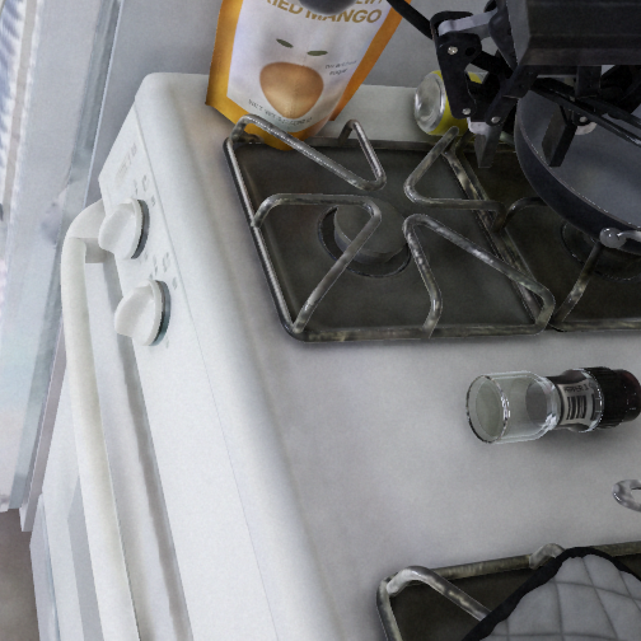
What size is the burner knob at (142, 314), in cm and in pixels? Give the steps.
Physical size ≈ 5.1 cm
Edge pixels: (138, 344), (147, 278)
Apparent size = √((147 − 138)² + (344 − 278)²) = 67 px
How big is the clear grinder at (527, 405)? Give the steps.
Physical size ≈ 9.1 cm
Edge pixels: (465, 411), (602, 398)
Apparent size = √((602 − 465)² + (411 − 398)²) = 138 px
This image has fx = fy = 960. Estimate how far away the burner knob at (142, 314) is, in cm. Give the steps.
Depth = focal length × physical size ÷ apparent size = 960 × 5.1 ÷ 67 = 73.1 cm
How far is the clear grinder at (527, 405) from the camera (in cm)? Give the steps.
Depth = focal length × physical size ÷ apparent size = 960 × 9.1 ÷ 138 = 63.3 cm
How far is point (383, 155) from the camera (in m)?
0.849
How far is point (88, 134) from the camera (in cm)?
90.9
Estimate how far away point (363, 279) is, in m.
0.750
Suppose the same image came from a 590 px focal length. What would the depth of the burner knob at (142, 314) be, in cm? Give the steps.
Depth = focal length × physical size ÷ apparent size = 590 × 5.1 ÷ 67 = 44.9 cm
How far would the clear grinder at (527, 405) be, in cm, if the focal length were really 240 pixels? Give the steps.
Depth = focal length × physical size ÷ apparent size = 240 × 9.1 ÷ 138 = 15.8 cm
